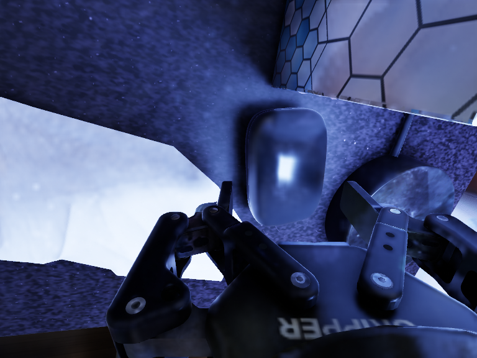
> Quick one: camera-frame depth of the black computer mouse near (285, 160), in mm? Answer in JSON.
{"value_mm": 156}
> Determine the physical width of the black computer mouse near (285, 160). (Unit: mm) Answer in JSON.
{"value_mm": 58}
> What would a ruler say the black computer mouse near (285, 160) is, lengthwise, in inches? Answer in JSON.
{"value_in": 3.4}
